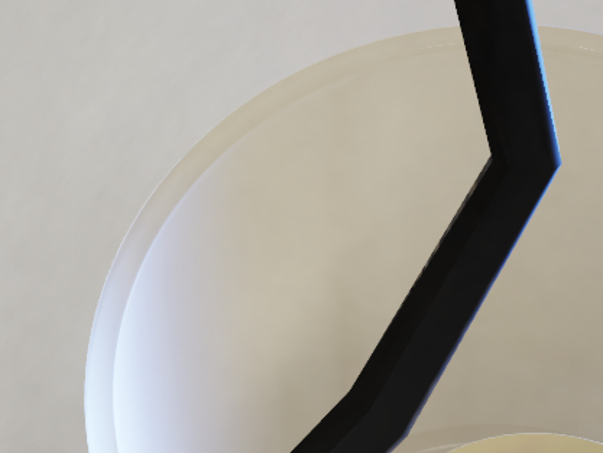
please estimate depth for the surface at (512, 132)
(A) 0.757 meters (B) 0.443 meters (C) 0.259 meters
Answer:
(C) 0.259 meters
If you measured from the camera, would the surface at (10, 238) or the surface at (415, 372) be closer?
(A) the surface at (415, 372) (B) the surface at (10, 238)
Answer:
(A) the surface at (415, 372)
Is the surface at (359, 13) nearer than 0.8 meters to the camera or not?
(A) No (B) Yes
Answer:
(B) Yes
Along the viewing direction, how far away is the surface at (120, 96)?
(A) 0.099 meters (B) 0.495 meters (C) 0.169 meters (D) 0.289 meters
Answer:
(B) 0.495 meters
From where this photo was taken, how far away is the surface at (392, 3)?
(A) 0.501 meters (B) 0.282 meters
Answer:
(A) 0.501 meters
